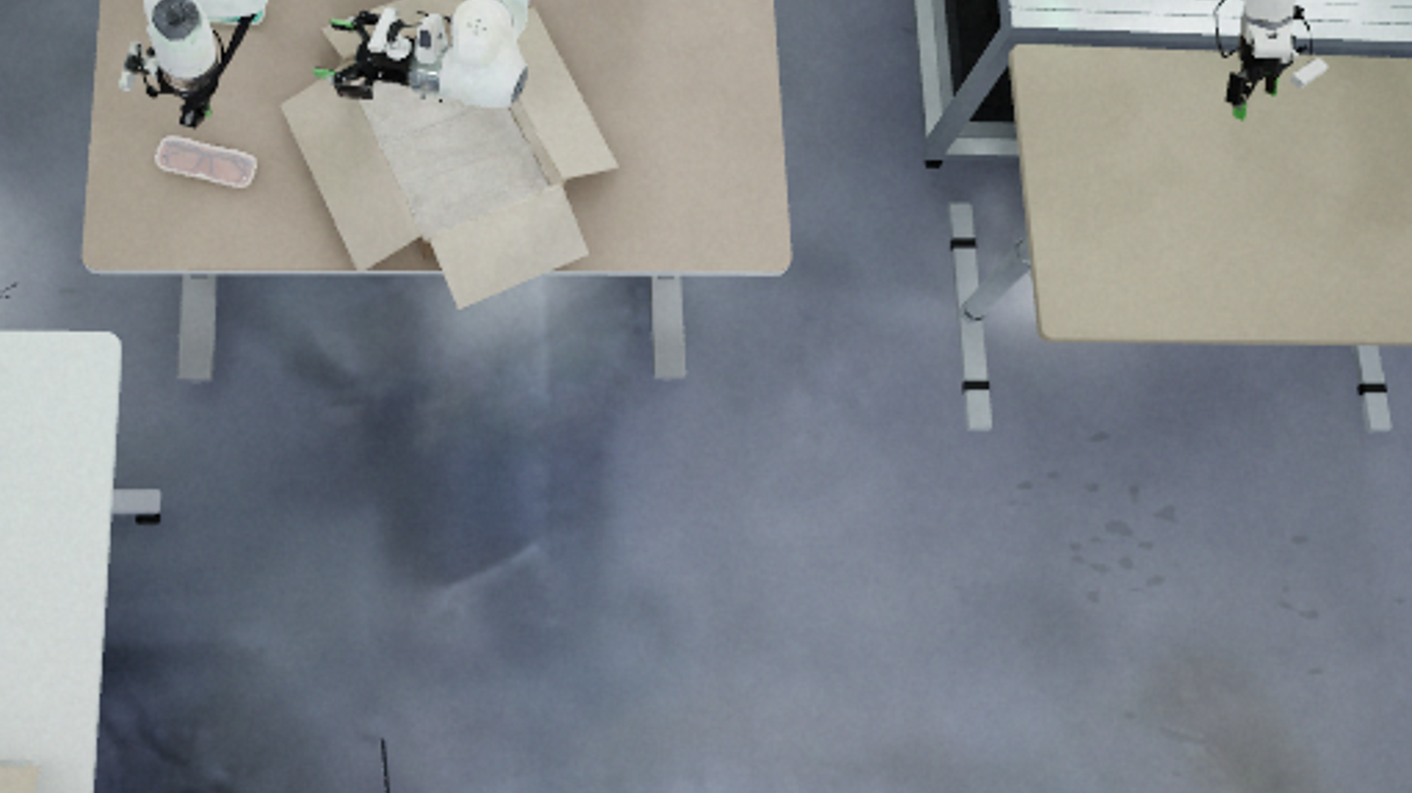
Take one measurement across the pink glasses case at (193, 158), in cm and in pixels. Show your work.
True span ≈ 16.3 cm
Edges: (158, 150), (253, 172)
Span in the image = √((253 - 158)² + (172 - 150)²) = 98 px
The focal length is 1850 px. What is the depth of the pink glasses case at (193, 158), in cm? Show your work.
Distance from the camera = focal length × true span / span in the image = 1850 × 16.3 / 98 = 307.7 cm
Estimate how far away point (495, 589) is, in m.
3.853
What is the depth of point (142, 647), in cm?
370.3
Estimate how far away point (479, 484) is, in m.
3.925
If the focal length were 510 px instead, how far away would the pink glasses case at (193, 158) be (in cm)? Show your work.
Distance from the camera = focal length × true span / span in the image = 510 × 16.3 / 98 = 84.8 cm
